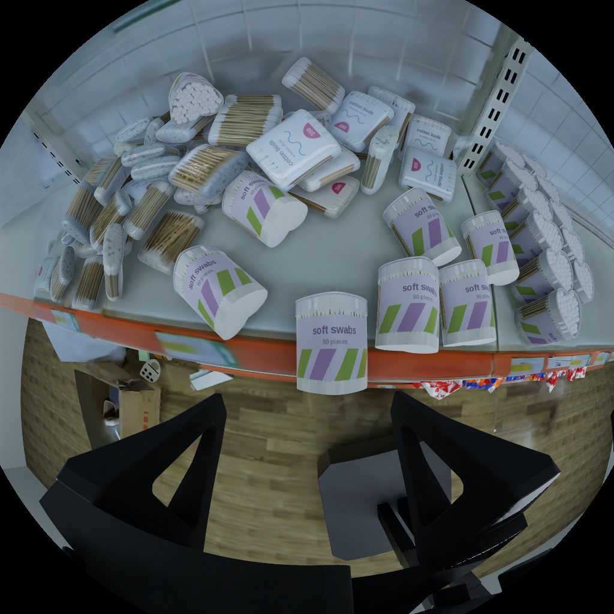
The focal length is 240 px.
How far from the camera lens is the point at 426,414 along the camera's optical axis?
70 mm

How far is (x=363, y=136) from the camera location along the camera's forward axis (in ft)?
0.704

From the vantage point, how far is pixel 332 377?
0.163 meters

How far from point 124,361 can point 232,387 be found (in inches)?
31.54

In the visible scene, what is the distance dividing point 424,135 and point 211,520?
1.802 meters

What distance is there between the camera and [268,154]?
0.628ft

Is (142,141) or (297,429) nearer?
(142,141)

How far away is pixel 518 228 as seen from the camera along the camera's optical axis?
203mm

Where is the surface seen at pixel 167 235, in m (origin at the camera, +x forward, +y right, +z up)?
(0.229, -0.158, 0.080)

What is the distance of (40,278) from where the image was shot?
23.1 centimetres

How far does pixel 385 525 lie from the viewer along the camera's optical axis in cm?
61.1

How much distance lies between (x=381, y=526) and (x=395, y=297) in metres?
1.160

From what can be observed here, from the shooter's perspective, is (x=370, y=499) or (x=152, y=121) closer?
(x=152, y=121)

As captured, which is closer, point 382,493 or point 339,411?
point 382,493

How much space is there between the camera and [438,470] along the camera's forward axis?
0.778 m

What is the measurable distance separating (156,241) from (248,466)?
1.232 meters

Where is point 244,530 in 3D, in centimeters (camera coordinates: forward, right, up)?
(90.9, -35.9, -129.6)
